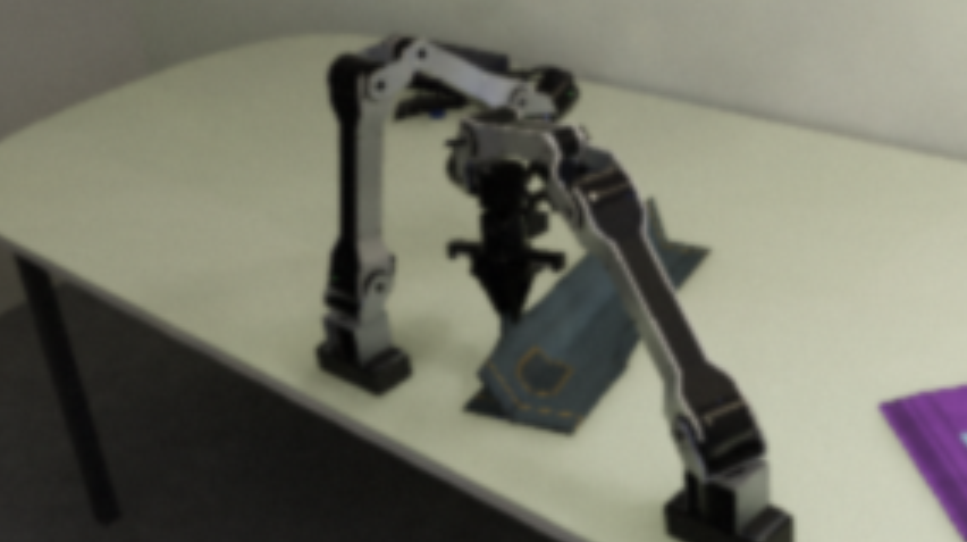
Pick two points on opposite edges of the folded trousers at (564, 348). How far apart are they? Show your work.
Physical size ≈ 17.3 cm
Endpoints: (500, 320), (622, 374)
Apparent size = √((622 - 500)² + (374 - 320)²) = 133 px
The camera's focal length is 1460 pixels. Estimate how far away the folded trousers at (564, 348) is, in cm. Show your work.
Distance from the camera = focal length × physical size / apparent size = 1460 × 17.3 / 133 = 189.9 cm
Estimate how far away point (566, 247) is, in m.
2.190
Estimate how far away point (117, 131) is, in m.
2.854
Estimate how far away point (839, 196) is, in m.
2.218
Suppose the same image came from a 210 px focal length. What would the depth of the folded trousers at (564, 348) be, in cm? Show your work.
Distance from the camera = focal length × physical size / apparent size = 210 × 17.3 / 133 = 27.3 cm
